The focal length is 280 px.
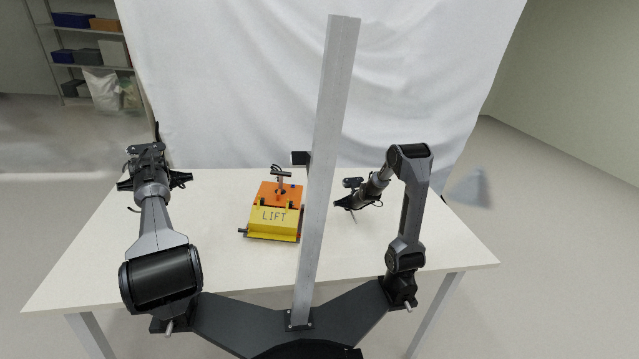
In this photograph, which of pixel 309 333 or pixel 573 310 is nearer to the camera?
pixel 309 333

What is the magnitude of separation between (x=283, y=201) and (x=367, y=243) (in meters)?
0.346

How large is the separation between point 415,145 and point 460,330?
1.416 m

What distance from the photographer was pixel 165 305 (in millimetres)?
386

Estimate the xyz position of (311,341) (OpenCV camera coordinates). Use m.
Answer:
(-0.021, 0.403, 0.686)

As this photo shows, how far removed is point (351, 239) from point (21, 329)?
1.658 meters

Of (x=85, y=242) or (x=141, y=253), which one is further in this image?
(x=85, y=242)

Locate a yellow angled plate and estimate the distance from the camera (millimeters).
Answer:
[276, 223], 945 millimeters

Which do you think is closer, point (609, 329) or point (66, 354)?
point (66, 354)

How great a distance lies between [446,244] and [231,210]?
33.17 inches

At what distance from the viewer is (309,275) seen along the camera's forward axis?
0.586 m

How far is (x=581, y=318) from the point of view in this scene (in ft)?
5.684

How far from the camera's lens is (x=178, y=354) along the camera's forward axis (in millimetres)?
1311

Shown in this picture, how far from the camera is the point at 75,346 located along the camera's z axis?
129.3 cm

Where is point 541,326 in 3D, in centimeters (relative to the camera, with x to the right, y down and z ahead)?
(132.2, 87.9, 164.9)

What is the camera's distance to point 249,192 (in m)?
1.208

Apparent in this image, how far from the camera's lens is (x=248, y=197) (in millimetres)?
1177

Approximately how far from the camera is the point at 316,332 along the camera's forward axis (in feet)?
2.280
